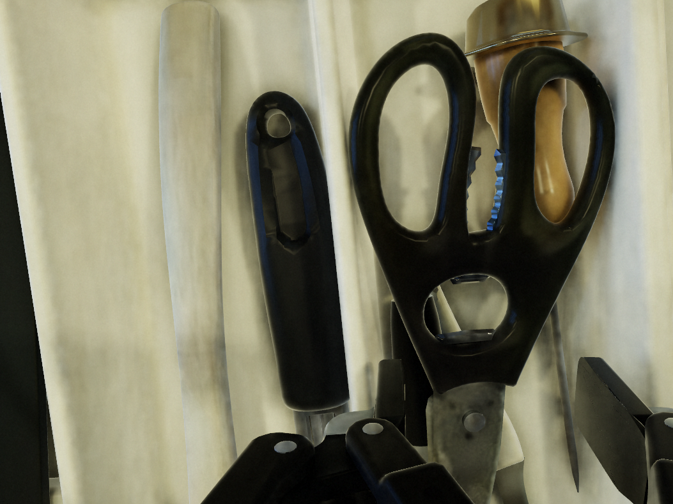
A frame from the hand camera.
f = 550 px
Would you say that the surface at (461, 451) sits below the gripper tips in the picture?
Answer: Yes.
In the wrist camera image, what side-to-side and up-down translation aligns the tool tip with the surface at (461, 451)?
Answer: Left by 0.2 inches, down by 1.1 inches.
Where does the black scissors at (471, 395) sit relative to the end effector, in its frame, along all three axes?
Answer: Left by 0.1 inches, down by 0.4 inches, forward by 0.6 inches.
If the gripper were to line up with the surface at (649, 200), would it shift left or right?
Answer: Right.
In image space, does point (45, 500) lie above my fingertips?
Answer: No.
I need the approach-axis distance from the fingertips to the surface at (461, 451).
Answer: 0.5 inches.
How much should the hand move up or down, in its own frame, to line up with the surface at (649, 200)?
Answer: Up by 2.3 inches.
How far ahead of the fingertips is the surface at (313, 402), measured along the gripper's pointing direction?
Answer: 0.9 inches.
